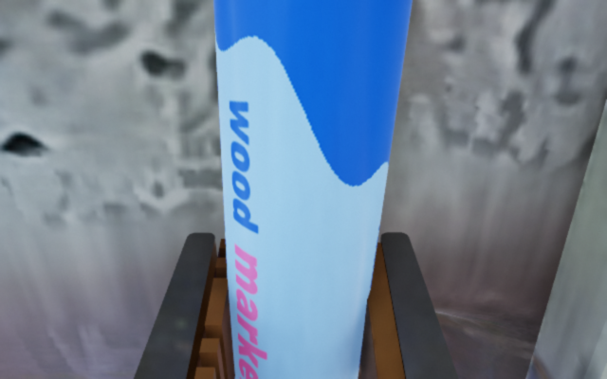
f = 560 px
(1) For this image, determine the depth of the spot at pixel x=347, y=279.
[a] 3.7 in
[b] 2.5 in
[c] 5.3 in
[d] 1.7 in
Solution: b
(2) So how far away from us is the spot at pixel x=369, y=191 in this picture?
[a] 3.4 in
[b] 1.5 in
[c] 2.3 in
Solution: c
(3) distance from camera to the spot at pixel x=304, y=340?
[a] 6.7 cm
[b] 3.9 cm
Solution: a
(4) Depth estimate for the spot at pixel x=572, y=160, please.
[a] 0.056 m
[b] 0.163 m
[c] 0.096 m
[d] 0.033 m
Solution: c
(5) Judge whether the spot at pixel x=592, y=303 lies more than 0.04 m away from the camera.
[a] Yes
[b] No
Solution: a
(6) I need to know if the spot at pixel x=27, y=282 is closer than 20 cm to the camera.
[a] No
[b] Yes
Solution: b
